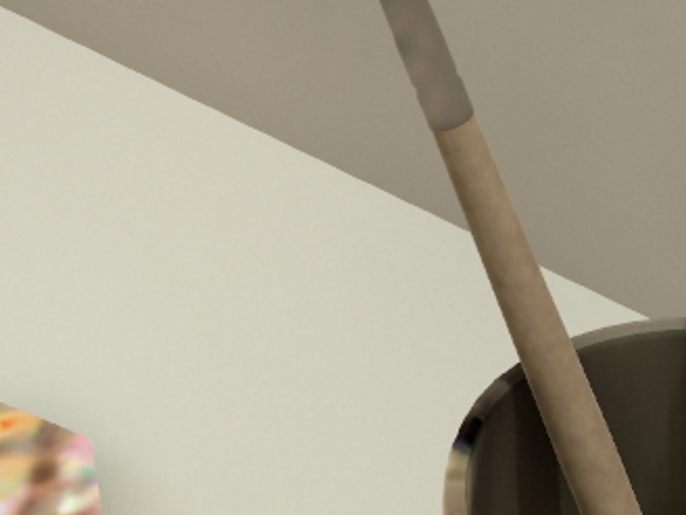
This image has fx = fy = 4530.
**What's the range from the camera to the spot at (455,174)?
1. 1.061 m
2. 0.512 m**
2

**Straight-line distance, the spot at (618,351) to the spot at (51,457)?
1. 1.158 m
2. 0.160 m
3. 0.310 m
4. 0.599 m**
2

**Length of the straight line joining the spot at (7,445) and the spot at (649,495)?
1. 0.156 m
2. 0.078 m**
1

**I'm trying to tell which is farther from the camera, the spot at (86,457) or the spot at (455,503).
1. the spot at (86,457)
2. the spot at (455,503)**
1

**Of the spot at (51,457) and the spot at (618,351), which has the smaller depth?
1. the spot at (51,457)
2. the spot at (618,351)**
2

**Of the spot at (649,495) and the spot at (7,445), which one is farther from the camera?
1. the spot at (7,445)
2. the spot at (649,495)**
1

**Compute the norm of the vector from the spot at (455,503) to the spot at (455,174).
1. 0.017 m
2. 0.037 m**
2

